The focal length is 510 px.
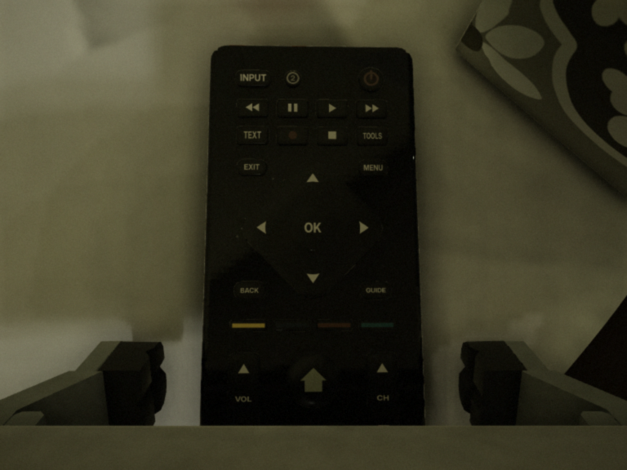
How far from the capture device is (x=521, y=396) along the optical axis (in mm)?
113

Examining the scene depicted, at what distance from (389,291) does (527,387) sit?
0.037 meters

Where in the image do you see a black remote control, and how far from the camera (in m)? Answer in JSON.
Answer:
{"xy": [332, 319], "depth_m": 0.126}

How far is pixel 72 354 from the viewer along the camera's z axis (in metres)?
0.149

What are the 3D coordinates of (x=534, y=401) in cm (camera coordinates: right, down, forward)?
(4.8, 3.6, 11.0)

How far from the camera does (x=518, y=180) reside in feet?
0.535

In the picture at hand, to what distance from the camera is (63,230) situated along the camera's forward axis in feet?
0.510

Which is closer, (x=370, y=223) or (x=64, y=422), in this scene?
(x=64, y=422)

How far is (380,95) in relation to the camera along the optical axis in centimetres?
13.6

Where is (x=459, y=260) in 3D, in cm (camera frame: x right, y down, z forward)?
(4.5, 0.8, 15.8)

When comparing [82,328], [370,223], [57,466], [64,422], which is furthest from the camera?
[82,328]

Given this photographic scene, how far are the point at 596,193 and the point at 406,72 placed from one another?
0.252 feet

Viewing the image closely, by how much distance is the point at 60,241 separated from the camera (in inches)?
6.09

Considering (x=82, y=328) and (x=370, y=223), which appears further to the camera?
(x=82, y=328)

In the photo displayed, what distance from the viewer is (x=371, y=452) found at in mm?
72

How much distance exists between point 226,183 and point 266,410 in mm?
57

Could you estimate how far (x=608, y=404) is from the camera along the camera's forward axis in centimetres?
9.8

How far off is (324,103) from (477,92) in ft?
0.205
